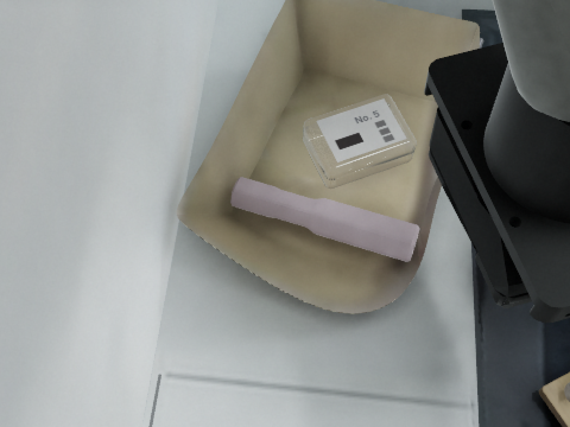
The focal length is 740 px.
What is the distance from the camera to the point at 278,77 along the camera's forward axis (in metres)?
0.45

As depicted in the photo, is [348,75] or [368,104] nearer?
[368,104]

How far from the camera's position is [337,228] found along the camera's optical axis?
0.40 metres

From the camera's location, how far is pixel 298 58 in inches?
18.48

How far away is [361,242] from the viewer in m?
0.40

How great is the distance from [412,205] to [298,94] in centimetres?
10.4

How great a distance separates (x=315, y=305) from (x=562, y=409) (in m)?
0.13

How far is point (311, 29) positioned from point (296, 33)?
1.1 centimetres

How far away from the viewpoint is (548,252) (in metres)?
0.23

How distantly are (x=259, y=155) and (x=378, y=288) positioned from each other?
0.360 feet

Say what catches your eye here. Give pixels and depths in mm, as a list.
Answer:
- clear plastic box (331, 146): 419 mm

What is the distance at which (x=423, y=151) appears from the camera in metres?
0.45

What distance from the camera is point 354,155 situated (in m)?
0.42

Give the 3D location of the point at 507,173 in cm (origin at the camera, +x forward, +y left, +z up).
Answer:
(23.9, -7.1, 1.3)

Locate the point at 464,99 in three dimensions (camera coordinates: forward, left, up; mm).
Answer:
(265, -64, 41)

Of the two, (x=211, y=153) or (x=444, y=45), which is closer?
(x=211, y=153)

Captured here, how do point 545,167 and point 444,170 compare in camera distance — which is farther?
point 444,170

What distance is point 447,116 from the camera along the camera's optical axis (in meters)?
0.27
